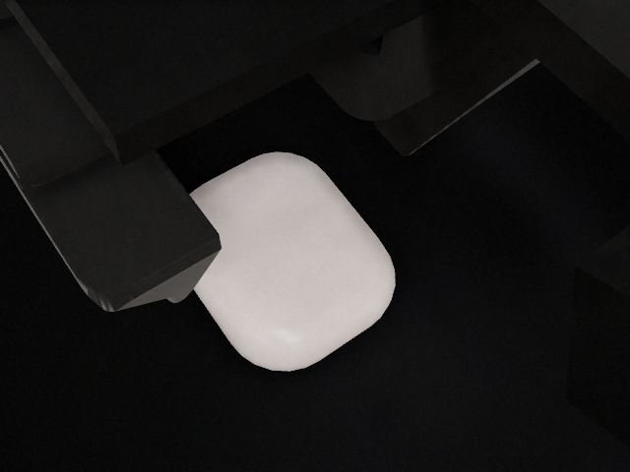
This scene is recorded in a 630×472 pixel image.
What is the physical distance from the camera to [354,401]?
0.201 meters

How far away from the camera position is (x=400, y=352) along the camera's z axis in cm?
20.9

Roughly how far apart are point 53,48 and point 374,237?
130 millimetres

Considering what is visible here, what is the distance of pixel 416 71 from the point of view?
113 mm

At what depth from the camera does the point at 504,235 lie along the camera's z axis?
231mm

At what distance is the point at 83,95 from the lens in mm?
83

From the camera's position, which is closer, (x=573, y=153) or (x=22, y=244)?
(x=22, y=244)

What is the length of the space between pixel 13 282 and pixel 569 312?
0.536 feet

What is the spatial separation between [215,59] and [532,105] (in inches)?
7.61

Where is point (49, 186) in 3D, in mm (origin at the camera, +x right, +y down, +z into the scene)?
(-40, -7, 109)

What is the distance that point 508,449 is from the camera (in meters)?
0.199

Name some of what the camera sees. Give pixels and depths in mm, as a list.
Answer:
- small white case (287,277): 194 mm

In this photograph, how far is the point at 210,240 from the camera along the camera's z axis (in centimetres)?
10.7

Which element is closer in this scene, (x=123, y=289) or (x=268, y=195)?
(x=123, y=289)

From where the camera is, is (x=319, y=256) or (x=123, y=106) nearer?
(x=123, y=106)

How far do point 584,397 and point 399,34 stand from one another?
2.12 inches

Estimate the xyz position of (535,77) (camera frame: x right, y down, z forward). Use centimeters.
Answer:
(8.0, -5.7, 26.3)

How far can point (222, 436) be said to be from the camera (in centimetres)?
19.3
